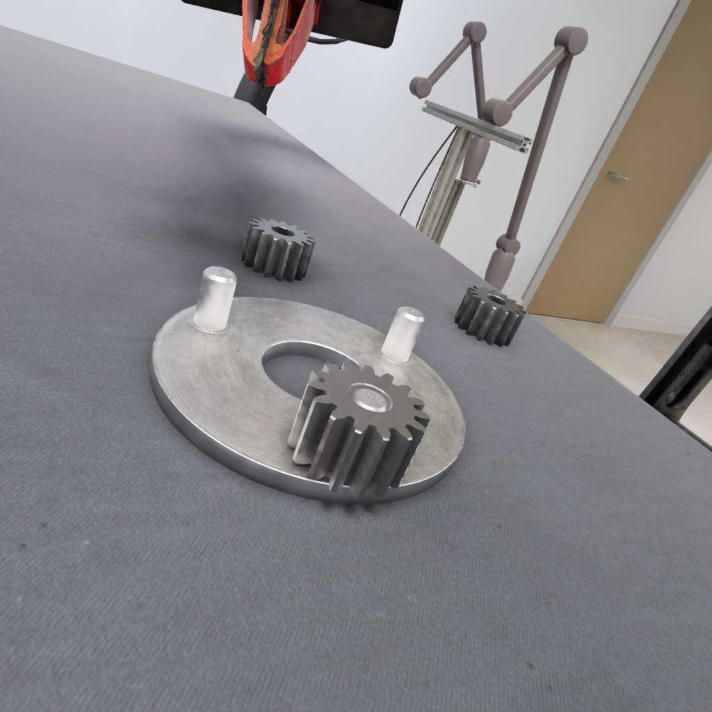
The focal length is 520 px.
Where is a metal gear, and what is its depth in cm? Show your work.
Pixel: (263, 253)
Opposite edges: (244, 241), (309, 259)
Size in pixels = sqrt((309 - 244)^2 + (259 - 241)^2) = 67 px
Physical size: about 4.2 cm
Distance from the camera = focal length * physical size / size in pixels = 520 * 4.2 / 67 = 32.6 cm
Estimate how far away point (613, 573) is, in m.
0.189
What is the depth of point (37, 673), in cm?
10.5
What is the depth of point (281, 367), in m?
0.236
